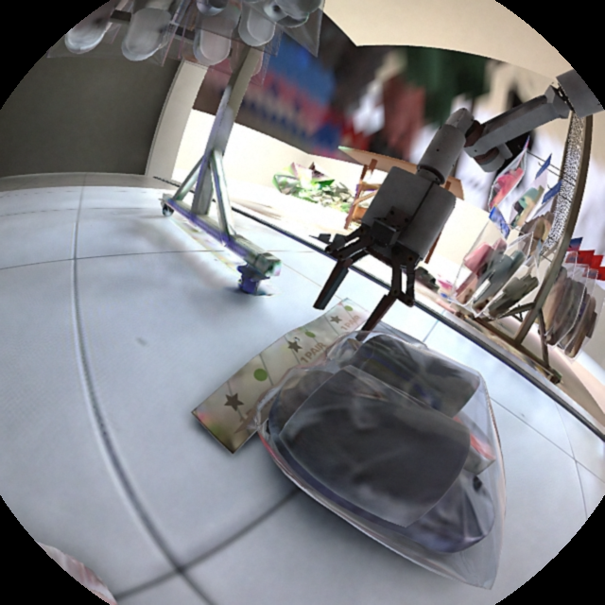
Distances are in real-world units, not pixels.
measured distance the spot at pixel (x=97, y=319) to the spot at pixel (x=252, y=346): 171 millimeters
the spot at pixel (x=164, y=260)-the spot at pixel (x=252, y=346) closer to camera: the spot at pixel (x=252, y=346)
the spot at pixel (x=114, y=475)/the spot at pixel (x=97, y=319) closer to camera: the spot at pixel (x=114, y=475)
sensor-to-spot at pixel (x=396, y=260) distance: 248 millimeters
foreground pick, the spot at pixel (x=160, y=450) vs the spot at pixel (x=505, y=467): the spot at pixel (x=160, y=450)
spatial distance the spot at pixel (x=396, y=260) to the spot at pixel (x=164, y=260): 348 millimeters
